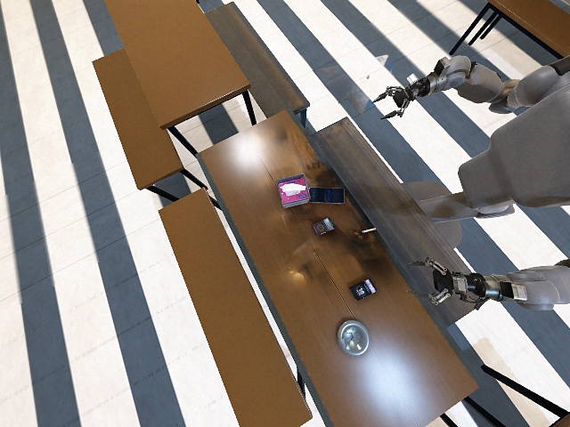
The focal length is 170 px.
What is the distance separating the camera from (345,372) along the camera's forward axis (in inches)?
27.04

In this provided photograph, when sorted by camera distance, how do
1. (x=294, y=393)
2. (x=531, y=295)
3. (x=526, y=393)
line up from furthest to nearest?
(x=526, y=393), (x=294, y=393), (x=531, y=295)

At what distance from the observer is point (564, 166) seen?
464 millimetres

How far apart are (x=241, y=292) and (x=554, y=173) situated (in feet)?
4.309

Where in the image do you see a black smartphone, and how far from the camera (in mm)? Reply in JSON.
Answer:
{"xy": [320, 197], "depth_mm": 854}

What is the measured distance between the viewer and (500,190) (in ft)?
2.038

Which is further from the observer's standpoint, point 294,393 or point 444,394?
point 294,393

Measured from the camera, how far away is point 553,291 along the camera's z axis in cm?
45.3

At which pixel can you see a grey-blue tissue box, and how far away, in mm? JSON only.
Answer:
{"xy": [298, 177], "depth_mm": 829}

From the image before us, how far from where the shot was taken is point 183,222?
46.98 inches

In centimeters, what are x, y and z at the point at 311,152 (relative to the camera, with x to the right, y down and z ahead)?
(14.1, -32.6, 93.0)

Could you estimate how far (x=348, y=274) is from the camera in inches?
30.46

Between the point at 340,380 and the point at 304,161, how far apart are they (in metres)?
0.967

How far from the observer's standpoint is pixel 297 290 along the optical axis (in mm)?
767

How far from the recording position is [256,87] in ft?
4.759

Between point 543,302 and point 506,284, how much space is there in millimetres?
93

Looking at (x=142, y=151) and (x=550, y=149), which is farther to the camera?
(x=142, y=151)

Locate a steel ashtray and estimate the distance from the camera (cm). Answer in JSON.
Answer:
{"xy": [357, 342], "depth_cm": 70.8}

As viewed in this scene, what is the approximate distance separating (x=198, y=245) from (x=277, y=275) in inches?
25.78

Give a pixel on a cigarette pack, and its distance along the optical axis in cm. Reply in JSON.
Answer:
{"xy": [359, 291], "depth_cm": 73.3}

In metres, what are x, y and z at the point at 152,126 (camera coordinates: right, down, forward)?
(-1.067, -0.700, 1.401)
